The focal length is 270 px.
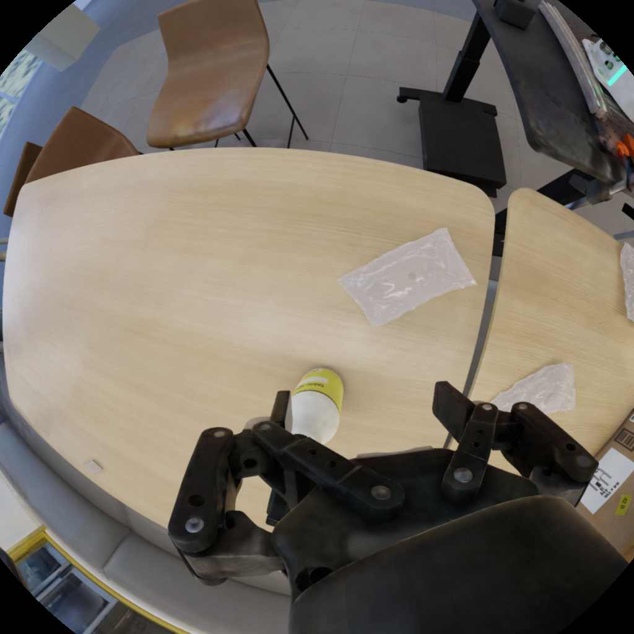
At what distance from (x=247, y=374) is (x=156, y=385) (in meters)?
0.20

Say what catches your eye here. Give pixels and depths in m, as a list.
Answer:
- chair (219, 84): 0.665 m

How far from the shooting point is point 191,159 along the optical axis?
423 millimetres

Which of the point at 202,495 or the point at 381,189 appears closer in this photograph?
the point at 202,495

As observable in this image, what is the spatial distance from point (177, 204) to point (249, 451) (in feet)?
1.59

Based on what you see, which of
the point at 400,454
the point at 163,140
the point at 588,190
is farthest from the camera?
the point at 163,140

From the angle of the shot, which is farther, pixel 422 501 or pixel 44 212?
pixel 44 212

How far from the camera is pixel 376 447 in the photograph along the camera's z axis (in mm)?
417

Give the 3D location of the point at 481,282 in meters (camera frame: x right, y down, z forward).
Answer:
(0.260, -0.055, 0.378)

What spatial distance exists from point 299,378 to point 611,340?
657 millimetres

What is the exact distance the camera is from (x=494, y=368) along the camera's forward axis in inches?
15.05

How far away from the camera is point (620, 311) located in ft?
1.08

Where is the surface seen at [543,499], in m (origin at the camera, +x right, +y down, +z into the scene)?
(0.041, 0.033, 0.030)

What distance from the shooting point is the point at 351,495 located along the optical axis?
0.200ft

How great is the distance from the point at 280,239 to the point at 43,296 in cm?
73.8

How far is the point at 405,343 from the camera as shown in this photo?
15.76 inches

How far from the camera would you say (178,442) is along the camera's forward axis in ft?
1.53

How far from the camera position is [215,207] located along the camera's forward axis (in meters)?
0.42
